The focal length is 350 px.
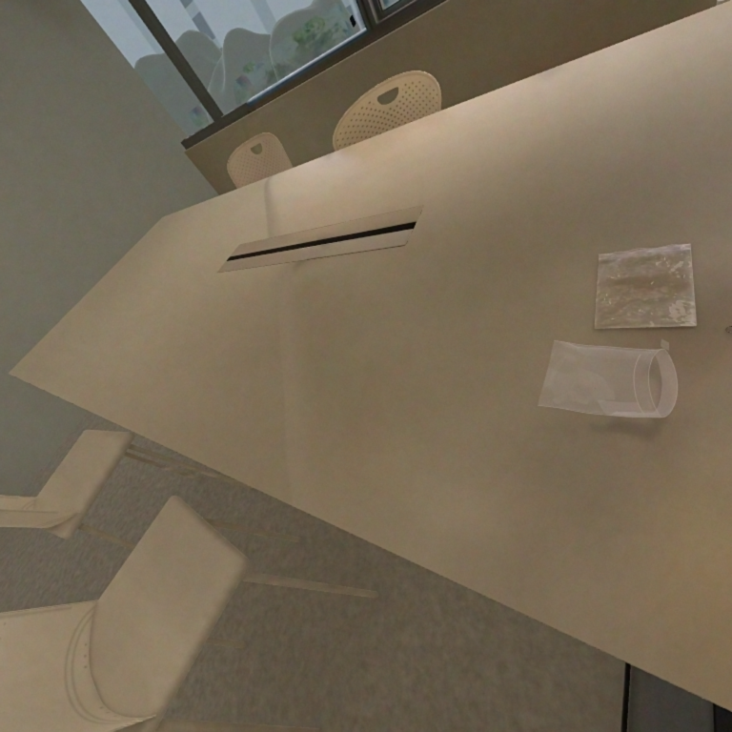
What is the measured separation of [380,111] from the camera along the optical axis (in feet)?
4.447

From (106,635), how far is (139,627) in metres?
0.123

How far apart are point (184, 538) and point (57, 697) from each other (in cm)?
37.6

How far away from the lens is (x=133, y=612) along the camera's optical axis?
91.4 centimetres

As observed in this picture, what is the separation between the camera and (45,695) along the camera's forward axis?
2.550 ft

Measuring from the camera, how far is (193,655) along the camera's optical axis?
786 millimetres

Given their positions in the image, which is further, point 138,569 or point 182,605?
point 138,569

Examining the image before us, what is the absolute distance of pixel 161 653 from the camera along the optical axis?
809 mm

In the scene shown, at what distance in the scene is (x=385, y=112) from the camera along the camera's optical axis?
1361 mm

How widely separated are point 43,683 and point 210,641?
61.9 cm

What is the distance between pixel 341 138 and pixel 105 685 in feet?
6.027

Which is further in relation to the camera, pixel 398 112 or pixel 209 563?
pixel 398 112

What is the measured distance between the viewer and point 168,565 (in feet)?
3.123

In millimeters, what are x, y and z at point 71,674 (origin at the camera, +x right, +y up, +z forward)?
(-716, -749, 842)

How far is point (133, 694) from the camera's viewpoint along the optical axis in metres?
0.782

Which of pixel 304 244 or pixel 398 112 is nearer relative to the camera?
pixel 304 244

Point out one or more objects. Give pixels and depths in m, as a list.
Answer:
- translucent plastic bag [641, 392]: 0.364 m
- clear plastic zip bag [644, 281]: 0.462 m

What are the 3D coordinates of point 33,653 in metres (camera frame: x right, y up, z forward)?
(-0.798, -0.690, 0.833)
